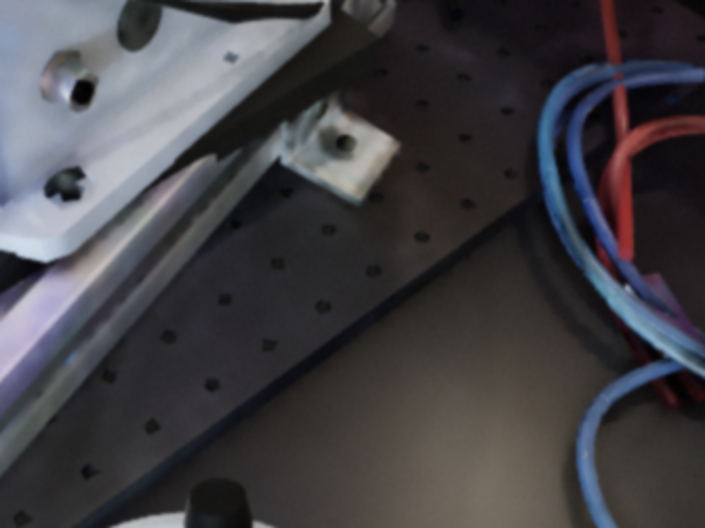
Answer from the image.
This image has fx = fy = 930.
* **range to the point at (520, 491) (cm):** 31.6
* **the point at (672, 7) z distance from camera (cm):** 45.4
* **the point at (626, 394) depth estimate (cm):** 34.2
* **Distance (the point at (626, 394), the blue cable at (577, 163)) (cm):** 9.1
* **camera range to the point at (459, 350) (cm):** 34.7
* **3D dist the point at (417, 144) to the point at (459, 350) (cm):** 9.3
